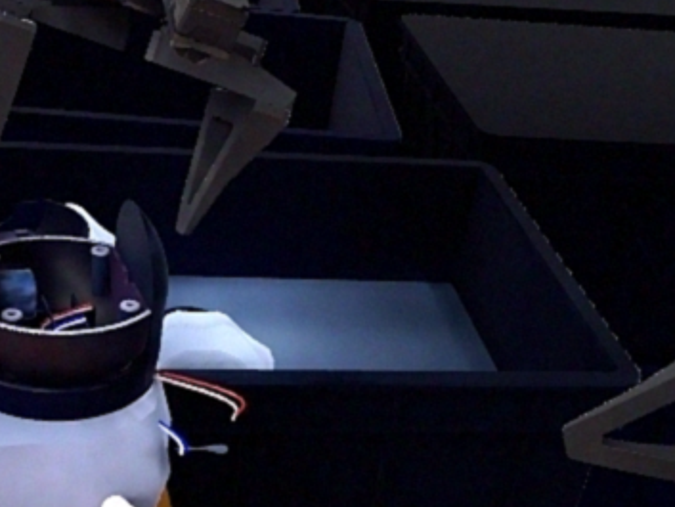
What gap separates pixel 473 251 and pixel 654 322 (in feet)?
1.292

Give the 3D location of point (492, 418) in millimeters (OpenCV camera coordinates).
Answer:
(127, 135, 1132)

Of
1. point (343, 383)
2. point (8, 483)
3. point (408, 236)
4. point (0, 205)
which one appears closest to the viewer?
point (8, 483)

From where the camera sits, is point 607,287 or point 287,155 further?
point 607,287

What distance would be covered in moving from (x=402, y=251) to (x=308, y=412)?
1.543ft

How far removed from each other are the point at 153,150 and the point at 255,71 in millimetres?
813

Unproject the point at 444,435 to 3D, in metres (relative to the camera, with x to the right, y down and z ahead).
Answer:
(0.089, 0.150, 1.142)

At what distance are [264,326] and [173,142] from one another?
0.829 feet

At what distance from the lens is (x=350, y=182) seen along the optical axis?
149.2 centimetres

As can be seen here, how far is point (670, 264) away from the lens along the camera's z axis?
1.749 meters

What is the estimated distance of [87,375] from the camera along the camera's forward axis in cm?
64.0

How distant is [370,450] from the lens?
113.6cm

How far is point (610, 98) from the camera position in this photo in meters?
1.768

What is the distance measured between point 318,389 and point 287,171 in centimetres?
43.3

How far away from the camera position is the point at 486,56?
1863 millimetres

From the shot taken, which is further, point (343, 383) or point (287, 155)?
point (287, 155)

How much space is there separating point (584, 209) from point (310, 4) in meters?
0.918

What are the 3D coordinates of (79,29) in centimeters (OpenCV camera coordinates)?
(-12.2, -10.6, 65.7)

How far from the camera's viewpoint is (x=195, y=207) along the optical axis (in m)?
0.670

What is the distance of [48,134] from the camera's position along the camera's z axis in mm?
1518

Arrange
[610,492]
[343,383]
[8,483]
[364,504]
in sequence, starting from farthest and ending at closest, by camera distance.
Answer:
[610,492]
[364,504]
[343,383]
[8,483]

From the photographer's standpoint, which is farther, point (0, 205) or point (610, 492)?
point (610, 492)

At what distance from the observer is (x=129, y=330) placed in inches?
25.00
